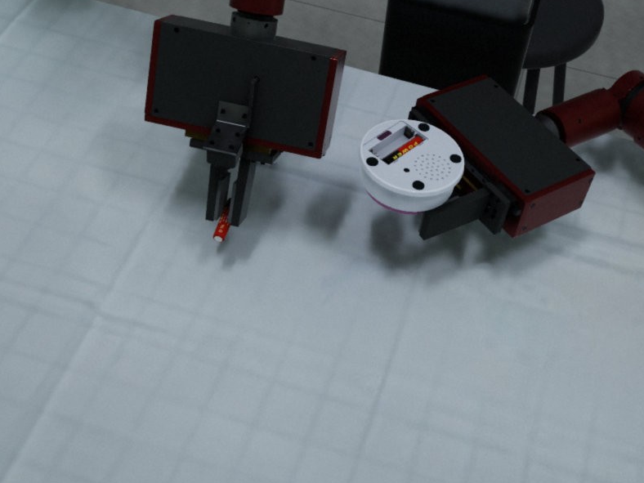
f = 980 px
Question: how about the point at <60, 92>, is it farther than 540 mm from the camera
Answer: yes

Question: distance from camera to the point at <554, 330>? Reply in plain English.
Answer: Roughly 854 mm from the viewpoint.

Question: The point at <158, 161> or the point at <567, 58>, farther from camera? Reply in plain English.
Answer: the point at <567, 58>

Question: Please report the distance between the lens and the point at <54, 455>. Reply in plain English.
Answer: 751 mm from the camera.

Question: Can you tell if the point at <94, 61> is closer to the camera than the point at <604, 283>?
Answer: no

